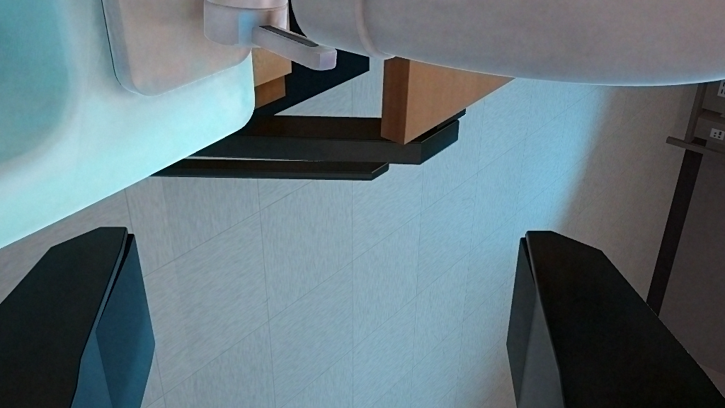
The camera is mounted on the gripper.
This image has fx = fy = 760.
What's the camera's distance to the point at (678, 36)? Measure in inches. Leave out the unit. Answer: 3.5
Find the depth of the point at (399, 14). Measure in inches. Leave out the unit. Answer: 3.6
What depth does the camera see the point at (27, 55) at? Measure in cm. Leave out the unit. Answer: 23.6
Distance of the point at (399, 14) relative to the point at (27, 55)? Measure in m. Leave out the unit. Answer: 0.181
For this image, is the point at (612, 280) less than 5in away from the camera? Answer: yep
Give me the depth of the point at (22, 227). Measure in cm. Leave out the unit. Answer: 22.8
